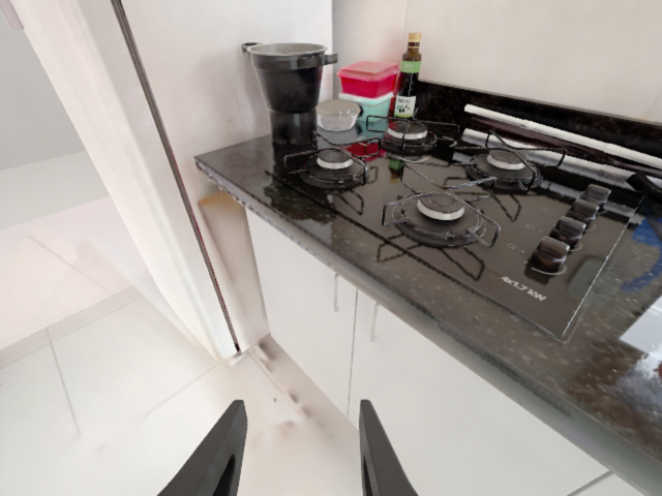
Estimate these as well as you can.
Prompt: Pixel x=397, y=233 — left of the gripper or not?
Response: no

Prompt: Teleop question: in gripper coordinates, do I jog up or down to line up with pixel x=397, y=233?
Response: To aim directly at pixel x=397, y=233, the end effector must shift, in its own frame, down.

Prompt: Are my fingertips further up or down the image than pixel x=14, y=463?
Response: In the image, the fingertips appear further up.

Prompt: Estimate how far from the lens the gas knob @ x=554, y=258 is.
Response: Estimated at 41.3 cm.

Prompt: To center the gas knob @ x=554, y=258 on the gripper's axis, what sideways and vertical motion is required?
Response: Move the gripper 30.2 cm to the right and 10.8 cm down.

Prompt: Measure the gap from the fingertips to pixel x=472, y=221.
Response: 44.4 cm from the fingertips.

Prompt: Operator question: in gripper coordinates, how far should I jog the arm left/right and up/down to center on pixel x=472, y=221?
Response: The in-plane displacement from the gripper axis to pixel x=472, y=221 amounts to 22.5 cm to the right and 9.3 cm down.

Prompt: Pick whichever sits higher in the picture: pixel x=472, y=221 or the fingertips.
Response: Pixel x=472, y=221 is higher in the picture.

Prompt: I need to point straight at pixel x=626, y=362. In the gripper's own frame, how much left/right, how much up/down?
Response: Aligning the claw with pixel x=626, y=362 in the end effector's frame takes 31.1 cm to the right and 15.4 cm down.

